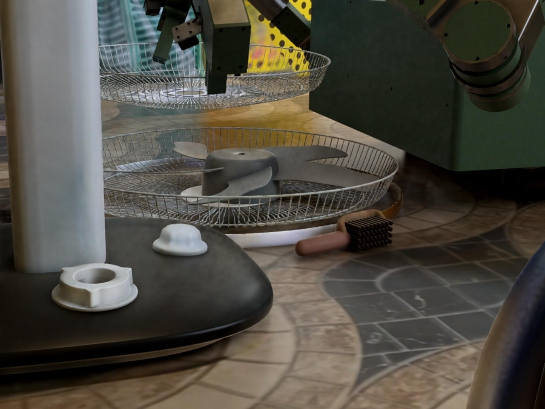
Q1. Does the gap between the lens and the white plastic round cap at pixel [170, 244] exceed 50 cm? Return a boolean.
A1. True

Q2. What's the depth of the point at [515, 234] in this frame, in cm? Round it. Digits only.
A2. 103

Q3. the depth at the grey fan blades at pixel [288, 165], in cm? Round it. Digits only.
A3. 116

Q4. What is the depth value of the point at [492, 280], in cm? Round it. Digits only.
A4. 87

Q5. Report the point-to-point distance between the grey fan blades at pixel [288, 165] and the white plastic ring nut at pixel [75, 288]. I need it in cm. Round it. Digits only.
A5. 53

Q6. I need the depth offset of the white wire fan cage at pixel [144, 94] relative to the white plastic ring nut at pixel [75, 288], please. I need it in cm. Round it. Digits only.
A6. 66

